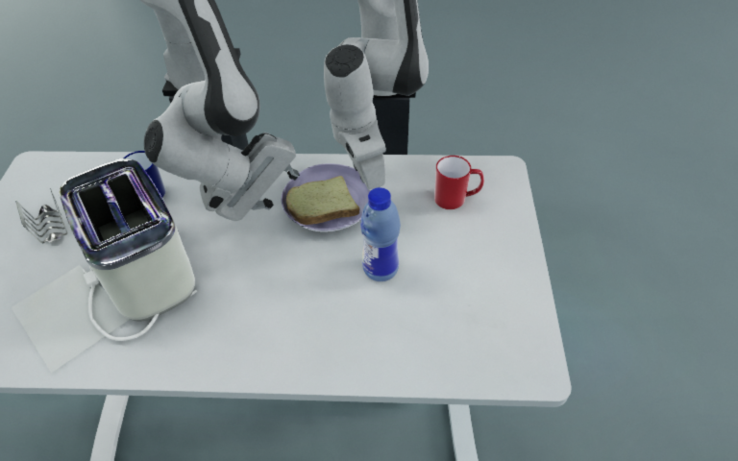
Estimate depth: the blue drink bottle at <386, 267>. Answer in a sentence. The camera's distance to the blue drink bottle at <386, 267> comes out to 3.6 ft.
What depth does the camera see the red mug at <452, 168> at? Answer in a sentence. The distance between the lens and the red mug at <452, 168> is 4.1 ft.
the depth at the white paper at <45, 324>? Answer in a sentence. The white paper at <45, 324> has a depth from the camera of 3.6 ft.
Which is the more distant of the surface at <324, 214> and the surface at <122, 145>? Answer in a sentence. Between the surface at <122, 145> and the surface at <324, 214>, the one that lies farther from the camera is the surface at <122, 145>.
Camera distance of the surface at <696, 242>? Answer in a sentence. The depth of the surface at <696, 242> is 6.7 ft.
